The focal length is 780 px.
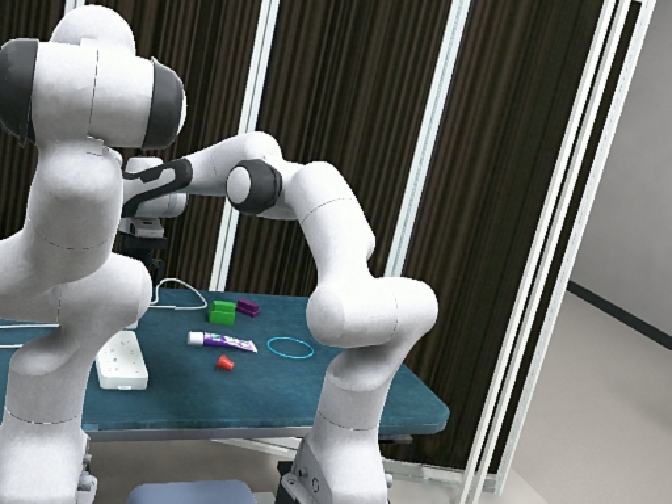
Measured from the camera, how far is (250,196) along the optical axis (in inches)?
54.87

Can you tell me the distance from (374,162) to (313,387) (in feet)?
3.043

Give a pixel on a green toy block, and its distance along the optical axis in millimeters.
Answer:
(217, 311), 1992 millimeters

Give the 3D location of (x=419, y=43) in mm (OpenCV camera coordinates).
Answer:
(251, -627, 2362)

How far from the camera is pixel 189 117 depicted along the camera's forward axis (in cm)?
240.8

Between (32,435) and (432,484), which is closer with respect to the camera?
(32,435)

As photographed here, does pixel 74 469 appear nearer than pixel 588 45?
Yes

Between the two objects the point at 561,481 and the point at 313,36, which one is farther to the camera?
the point at 561,481

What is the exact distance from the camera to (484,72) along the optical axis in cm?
237.3

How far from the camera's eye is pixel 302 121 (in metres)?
2.441

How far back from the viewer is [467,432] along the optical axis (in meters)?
2.734

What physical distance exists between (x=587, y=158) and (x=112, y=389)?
165.1cm

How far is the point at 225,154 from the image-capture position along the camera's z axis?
1.524 meters

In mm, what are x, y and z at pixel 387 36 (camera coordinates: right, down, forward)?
(156, -650, 2361)

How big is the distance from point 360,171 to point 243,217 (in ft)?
1.331

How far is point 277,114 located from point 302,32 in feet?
0.854

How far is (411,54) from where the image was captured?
93.37 inches

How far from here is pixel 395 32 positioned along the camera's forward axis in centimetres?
235.8
